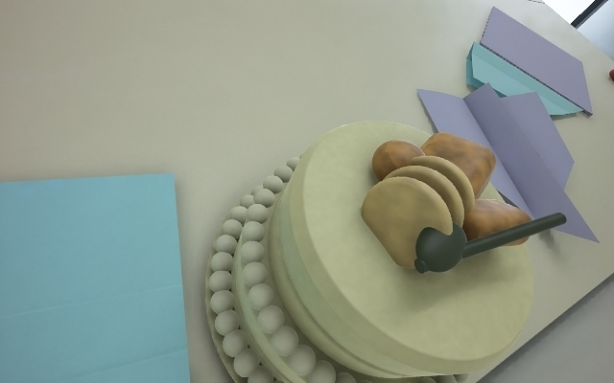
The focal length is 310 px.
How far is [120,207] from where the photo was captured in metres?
0.120

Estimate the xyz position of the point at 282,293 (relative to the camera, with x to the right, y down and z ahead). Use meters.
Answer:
(-0.007, 0.029, 0.088)

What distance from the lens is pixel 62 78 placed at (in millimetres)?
148

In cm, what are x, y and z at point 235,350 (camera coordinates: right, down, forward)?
(-2.3, 5.2, 10.1)

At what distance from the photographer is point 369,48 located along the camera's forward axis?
0.261m

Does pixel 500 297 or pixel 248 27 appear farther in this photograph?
pixel 248 27

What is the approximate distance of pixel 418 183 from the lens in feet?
0.221

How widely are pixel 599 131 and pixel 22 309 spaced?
0.471 m

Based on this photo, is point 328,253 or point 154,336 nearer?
point 328,253

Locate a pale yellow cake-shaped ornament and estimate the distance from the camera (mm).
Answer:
[362,241], 73 mm

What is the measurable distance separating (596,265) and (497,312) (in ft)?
0.640

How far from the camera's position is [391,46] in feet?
0.903

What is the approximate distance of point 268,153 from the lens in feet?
0.540

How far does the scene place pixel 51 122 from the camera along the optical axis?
13.5 cm

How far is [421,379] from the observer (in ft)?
0.298

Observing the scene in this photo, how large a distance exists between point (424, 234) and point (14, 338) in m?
0.121

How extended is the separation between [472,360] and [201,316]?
89 millimetres

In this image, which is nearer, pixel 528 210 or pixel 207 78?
pixel 207 78
